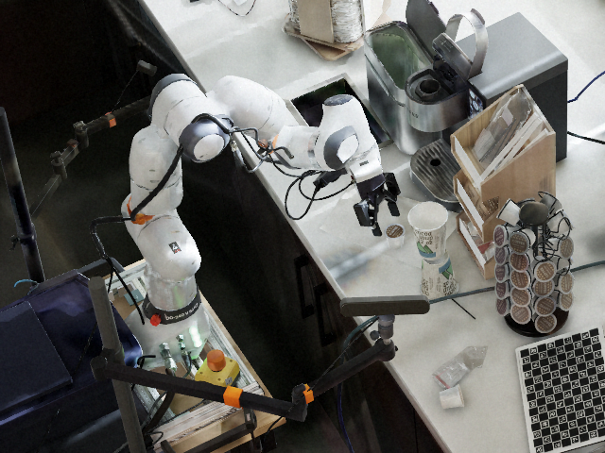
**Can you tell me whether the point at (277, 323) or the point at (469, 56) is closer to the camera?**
The point at (469, 56)

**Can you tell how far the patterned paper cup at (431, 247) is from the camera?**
4.30 m

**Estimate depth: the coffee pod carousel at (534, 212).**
4.10 m

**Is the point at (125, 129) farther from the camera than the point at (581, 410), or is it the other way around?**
The point at (125, 129)

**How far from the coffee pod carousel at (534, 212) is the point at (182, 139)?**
0.76 m

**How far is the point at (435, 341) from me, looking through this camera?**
4.34 m

